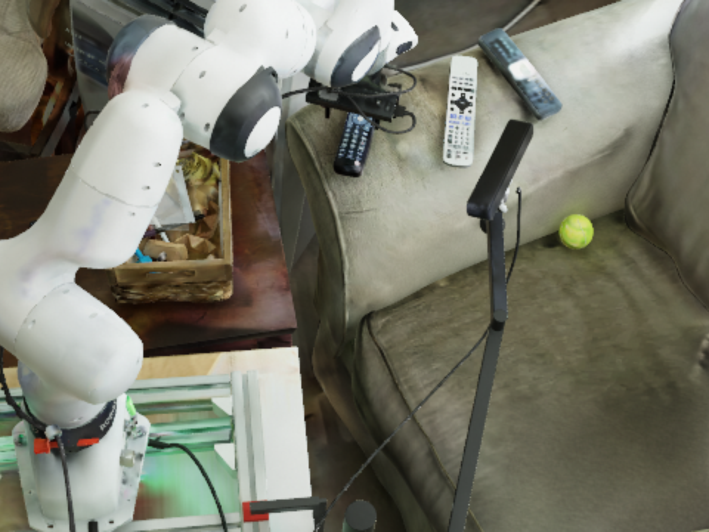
Question: How far does the camera sit from the tennis ball seen at <582, 234> in m? Leave out the unit.
Answer: 2.52

Question: If you stretched a string from the wooden block seen at <152, 246> straight to the silver remote seen at <457, 92>, how long would it be in m? Leave out the unit.
Answer: 0.56

Question: Is the camera more than 5 metres away from the silver remote seen at <457, 92>? (Y/N)
Answer: N

